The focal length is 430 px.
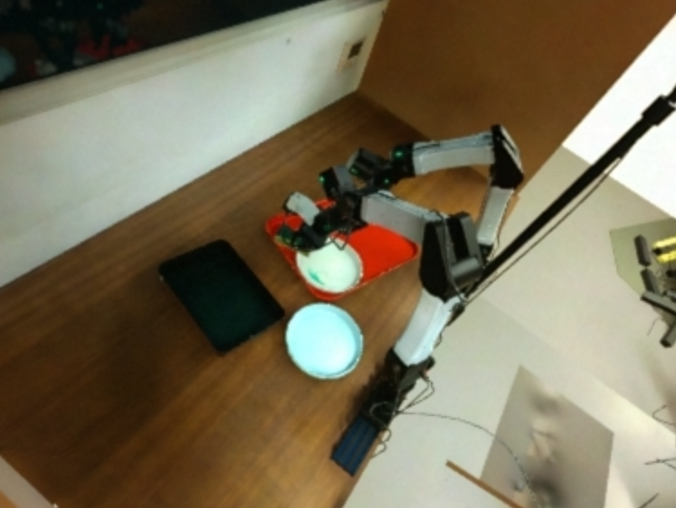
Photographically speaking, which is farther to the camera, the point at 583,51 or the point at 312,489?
the point at 583,51

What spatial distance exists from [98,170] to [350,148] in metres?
0.863

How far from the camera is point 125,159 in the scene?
0.949 meters

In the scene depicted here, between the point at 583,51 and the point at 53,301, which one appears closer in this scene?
the point at 53,301

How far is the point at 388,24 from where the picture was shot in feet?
5.219

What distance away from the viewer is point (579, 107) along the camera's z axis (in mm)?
1385

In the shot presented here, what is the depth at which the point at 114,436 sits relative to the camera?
2.536ft

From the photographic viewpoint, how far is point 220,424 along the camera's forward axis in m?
0.840

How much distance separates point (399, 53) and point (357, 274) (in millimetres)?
947

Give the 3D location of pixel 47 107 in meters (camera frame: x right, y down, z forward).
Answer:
(-0.484, -0.244, 0.729)

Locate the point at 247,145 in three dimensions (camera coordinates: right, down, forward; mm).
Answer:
(-280, -338, 1350)

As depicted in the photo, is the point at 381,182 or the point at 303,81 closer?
the point at 381,182

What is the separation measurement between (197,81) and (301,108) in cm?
56.4

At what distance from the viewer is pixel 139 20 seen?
0.816 metres

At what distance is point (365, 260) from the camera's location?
4.021 ft

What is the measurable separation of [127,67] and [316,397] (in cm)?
77.3

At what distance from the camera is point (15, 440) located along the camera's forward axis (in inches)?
28.61
